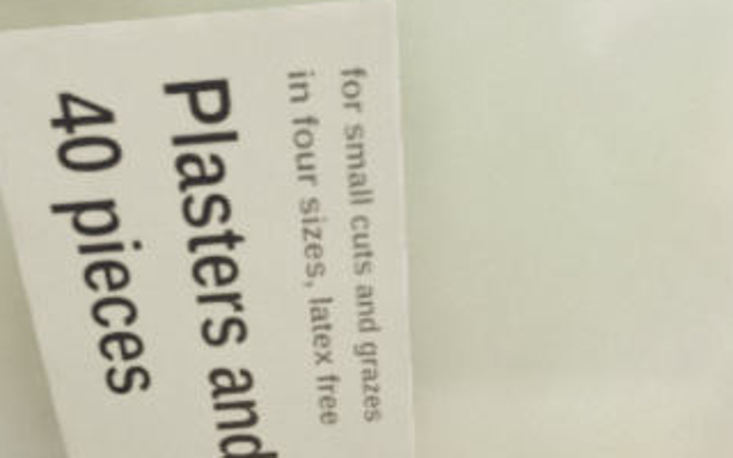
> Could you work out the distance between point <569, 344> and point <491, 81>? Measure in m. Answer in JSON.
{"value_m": 0.067}
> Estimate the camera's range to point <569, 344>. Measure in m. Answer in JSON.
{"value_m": 0.155}
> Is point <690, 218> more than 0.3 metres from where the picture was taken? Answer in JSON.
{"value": false}
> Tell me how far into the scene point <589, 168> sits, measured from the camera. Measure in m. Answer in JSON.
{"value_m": 0.145}
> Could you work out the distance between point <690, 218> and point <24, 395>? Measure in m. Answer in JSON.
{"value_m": 0.166}
